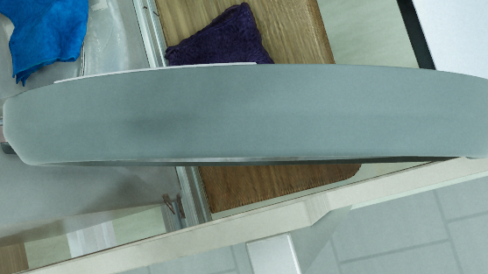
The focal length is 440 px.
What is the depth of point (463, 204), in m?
1.166
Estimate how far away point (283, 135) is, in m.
0.126
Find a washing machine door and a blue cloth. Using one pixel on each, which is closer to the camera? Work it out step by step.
Washing machine door: pixel (138, 114), depth ≈ 12.8 cm
Blue cloth: pixel (55, 31), depth ≈ 39.4 cm
Compare the depths: 12.8 < 39.4
Answer: washing machine door
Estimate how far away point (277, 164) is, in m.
0.349
